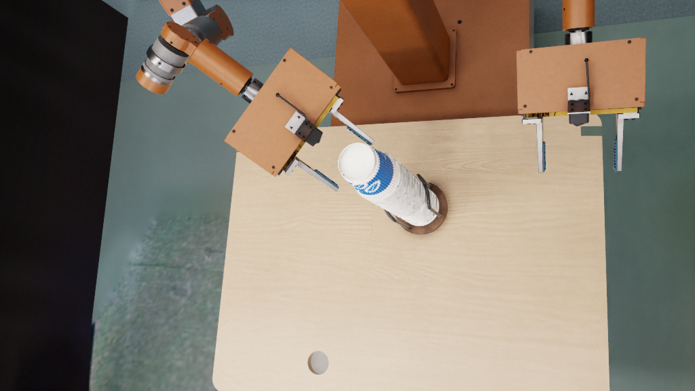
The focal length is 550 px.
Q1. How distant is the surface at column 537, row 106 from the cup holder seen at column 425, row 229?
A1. I'd say 0.41 m.

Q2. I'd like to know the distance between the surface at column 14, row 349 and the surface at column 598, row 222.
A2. Best guess: 1.84 m.

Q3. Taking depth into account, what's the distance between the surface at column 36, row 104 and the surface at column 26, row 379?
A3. That's roughly 0.95 m.

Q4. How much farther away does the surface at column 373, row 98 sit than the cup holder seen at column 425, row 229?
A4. Close to 0.49 m.

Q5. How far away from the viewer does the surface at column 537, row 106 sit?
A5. 0.76 m, roughly.

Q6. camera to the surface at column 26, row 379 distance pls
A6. Roughly 1.86 m from the viewpoint.

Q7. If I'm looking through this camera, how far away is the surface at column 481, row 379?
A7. I'd say 1.03 m.

